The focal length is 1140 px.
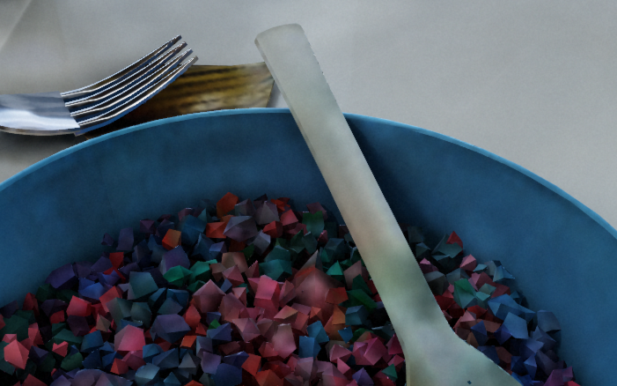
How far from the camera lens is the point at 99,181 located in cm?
28.3

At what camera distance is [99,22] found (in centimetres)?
44.3

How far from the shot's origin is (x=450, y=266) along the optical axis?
11.42 inches

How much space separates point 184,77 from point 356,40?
0.237ft

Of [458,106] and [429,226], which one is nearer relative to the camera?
[429,226]

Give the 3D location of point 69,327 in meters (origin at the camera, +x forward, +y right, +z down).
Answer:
(0.270, -0.057, 0.032)

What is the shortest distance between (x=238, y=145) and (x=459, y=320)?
7.2 cm

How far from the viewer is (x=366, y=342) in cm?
26.7

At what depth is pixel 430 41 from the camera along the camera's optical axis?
44.5 cm

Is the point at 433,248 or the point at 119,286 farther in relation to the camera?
the point at 433,248

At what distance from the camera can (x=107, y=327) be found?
0.264 meters

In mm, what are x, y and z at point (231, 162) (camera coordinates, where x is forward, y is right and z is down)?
(296, -20, -8)

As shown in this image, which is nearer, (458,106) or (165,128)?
(165,128)

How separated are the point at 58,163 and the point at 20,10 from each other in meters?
0.191

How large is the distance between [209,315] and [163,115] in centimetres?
14.5

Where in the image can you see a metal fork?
(36, 119)

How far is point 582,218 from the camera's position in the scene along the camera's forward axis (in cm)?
27.1

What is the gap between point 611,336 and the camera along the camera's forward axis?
26.4 cm

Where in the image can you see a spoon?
(383,238)
